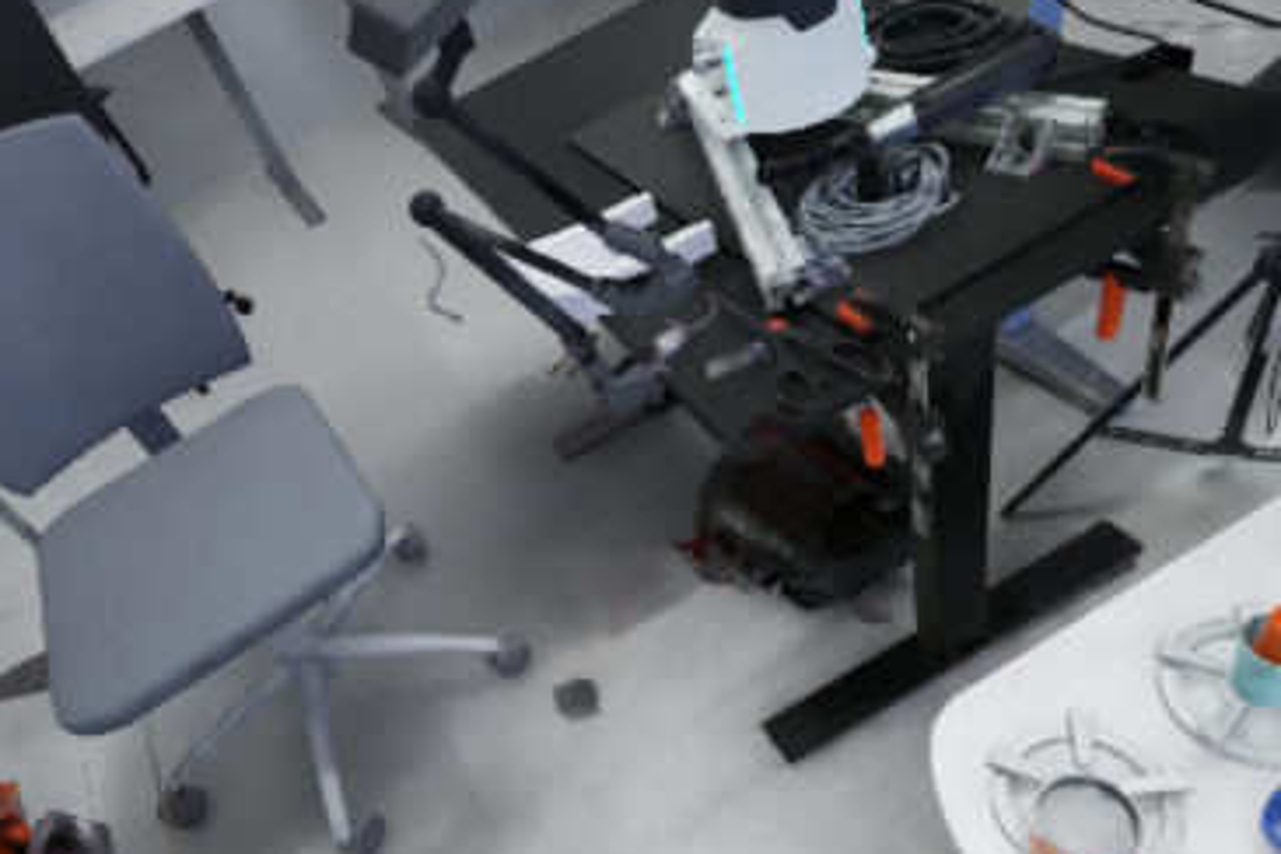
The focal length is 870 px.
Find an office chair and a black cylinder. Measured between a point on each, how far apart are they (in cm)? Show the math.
Office chair: at (54, 344), depth ≈ 125.6 cm
Black cylinder: at (1027, 57), depth ≈ 77.6 cm
Offset across the image ≈ 115.0 cm
Depth offset = 125.6 − 77.6 = 48.0 cm
Distance = √(offset across the image² + depth offset²) = √(115.0² + 48.0²) = 124.6 cm
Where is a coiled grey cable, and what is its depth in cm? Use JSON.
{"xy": [897, 229], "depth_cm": 77.7}
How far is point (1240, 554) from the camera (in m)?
0.78
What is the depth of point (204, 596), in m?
1.13
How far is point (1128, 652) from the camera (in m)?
0.76
